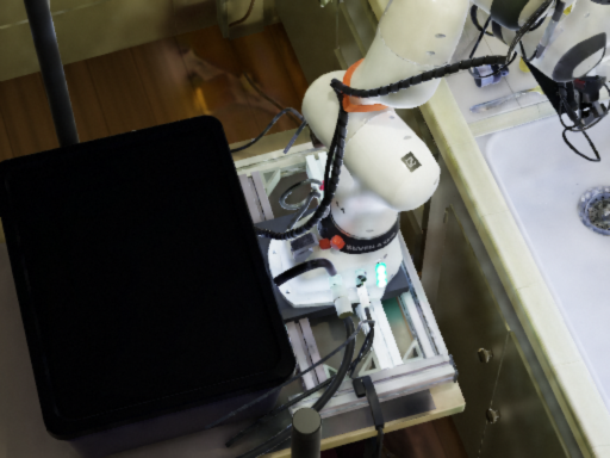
- what depth is the fork at pixel (486, 104) at
(in metres)
- From the look of it, the fork at pixel (486, 104) is 2.71 m from the camera.
- camera distance: the sink cabinet door at pixel (522, 426) less than the black rectangular slab at pixel (101, 268)? Reply YES or NO.
- NO.
- Work out how far pixel (377, 403) is from the camera's viewpoint. (in metres)
- Measured from the camera, pixel (377, 403) is 2.31 m away.
